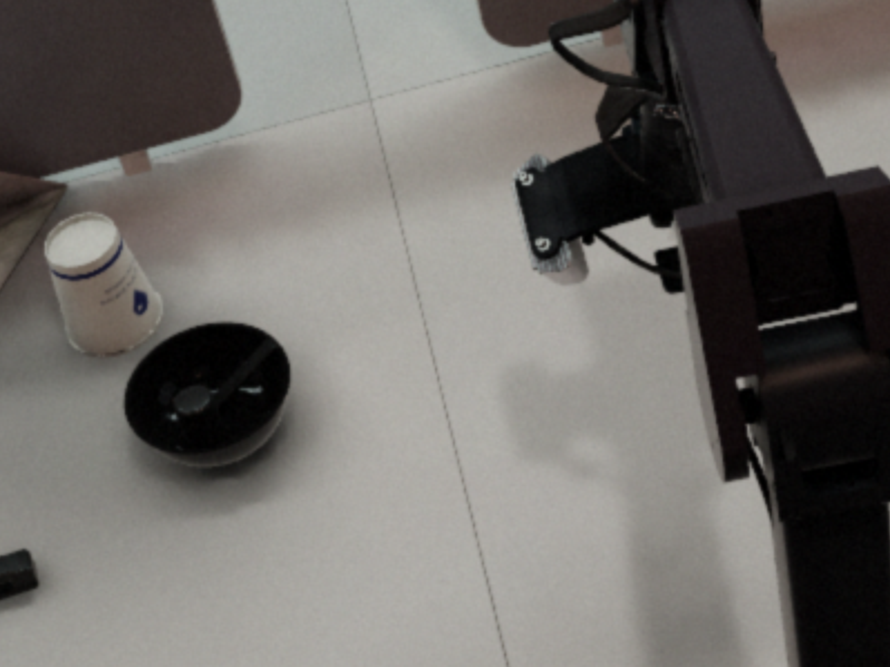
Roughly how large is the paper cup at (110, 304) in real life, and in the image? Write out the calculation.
True size ~ 10.8 cm
Opposite edges: (86, 214), (124, 354)
Size in the image = sqrt((124 - 86)**2 + (354 - 214)**2) = 145 px
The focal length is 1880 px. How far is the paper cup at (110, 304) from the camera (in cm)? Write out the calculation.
Depth = focal length * true size / size in the image = 1880 * 10.8 / 145 = 140.0 cm
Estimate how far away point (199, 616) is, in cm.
124.2
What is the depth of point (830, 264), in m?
0.759
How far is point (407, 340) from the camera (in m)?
1.352
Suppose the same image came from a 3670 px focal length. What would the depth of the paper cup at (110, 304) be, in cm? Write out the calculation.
Depth = focal length * true size / size in the image = 3670 * 10.8 / 145 = 273.4 cm
